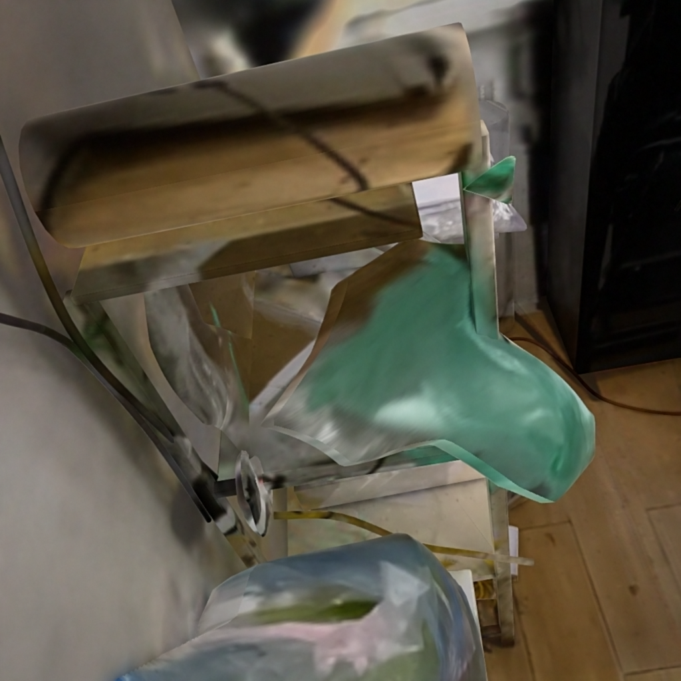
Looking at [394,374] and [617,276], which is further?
[617,276]

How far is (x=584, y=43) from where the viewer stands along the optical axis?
3.661 feet

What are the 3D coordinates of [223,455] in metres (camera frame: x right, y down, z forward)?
(-0.149, 0.145, 0.865)

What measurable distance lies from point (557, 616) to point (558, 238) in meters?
0.80

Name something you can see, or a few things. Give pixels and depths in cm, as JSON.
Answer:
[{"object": "light brown rounded slab", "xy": [355, 126], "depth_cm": 46.4}, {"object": "green plastic bag", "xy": [487, 408], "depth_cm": 63.9}, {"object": "small green plastic scrap", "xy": [485, 185], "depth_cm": 49.8}, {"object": "cord", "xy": [41, 328], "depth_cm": 52.3}]

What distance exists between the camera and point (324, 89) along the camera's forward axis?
464mm

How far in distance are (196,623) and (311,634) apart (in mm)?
226

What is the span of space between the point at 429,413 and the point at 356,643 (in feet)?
0.75

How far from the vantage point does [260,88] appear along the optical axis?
0.47 metres

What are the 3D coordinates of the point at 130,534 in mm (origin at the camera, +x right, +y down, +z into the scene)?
(-216, 199, 701)

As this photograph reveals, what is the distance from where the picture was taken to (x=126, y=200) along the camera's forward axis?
1.623 feet

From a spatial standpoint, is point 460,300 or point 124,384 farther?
point 124,384

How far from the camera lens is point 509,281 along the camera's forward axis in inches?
64.52

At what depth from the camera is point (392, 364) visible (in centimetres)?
63.1

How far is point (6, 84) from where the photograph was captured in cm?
62.0

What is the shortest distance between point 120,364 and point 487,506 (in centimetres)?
70.1

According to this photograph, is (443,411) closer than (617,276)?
Yes

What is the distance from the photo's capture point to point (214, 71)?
132.2cm
